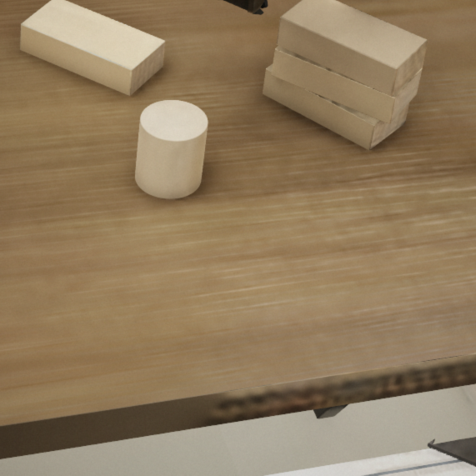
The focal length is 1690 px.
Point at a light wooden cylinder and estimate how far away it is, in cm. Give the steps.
Location: (169, 177)
Edges: (165, 199), (176, 100)
Span in pixels = √((176 − 165)² + (199 − 100)²) = 100 px
Real span ≈ 4.2 cm
Distance from the camera = focal length × real span ÷ span in pixels = 1690 × 4.2 ÷ 100 = 71.0 cm
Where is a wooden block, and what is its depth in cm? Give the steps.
Location: (365, 42)
Edges: (284, 13), (417, 71)
Span in pixels = √((417 − 284)² + (71 − 13)²) = 145 px
Real span ≈ 6.4 cm
Distance from the camera = focal length × real span ÷ span in pixels = 1690 × 6.4 ÷ 145 = 74.6 cm
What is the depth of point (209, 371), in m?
0.637
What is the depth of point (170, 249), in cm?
68.8
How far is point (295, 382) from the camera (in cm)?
63.9
